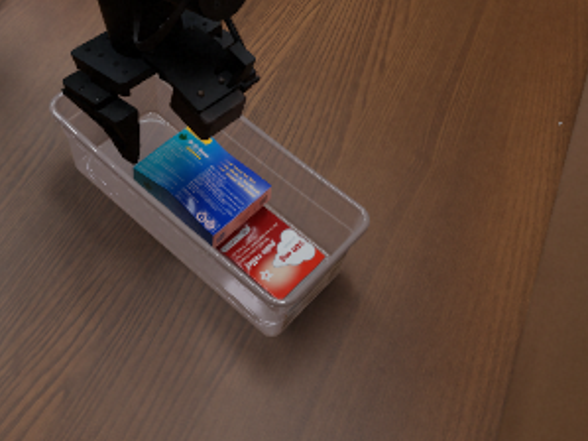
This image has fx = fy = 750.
Input: I'd like the distance from the camera to the surface at (x=411, y=327).
Options: 76.5 centimeters | 146.6 centimeters
Output: 76.5 centimeters
Input: For my depth test, please say which of the surface at (x=524, y=0) and the surface at (x=445, y=168) is the farther object.
Options: the surface at (x=445, y=168) | the surface at (x=524, y=0)
Output: the surface at (x=524, y=0)
Input: Tell me whether the surface at (x=101, y=426) is closer to the camera than the surface at (x=16, y=10).
Options: No | Yes
Output: Yes
Input: camera to the surface at (x=181, y=414) distance pls
Options: 403.1 centimeters | 125.7 centimeters | 225.1 centimeters | 70.2 centimeters
Output: 70.2 centimeters
Input: How far off is the surface at (x=445, y=168) from the surface at (x=411, y=327)?
Options: 45.6 centimeters | 20.9 centimeters
Output: 20.9 centimeters
